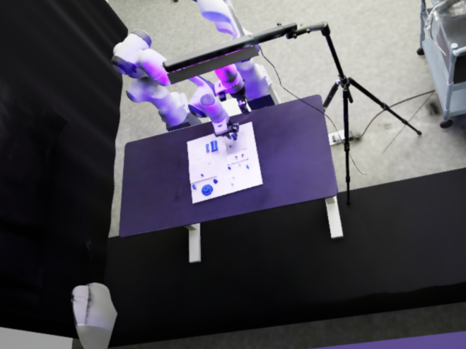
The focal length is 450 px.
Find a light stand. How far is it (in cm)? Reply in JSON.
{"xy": [263, 35], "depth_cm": 178.8}
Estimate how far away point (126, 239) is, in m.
3.270
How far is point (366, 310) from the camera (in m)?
2.557
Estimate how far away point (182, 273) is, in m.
3.015
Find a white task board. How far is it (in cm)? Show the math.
Pixel: (241, 176)
Edge pixels: (189, 172), (257, 153)
Size in pixels = √((257 - 189)² + (172 - 153)²) = 71 px
Real size ≈ 38.1 cm
Depth = focal length · real size / size in pixels = 450 · 38.1 / 71 = 241.5 cm
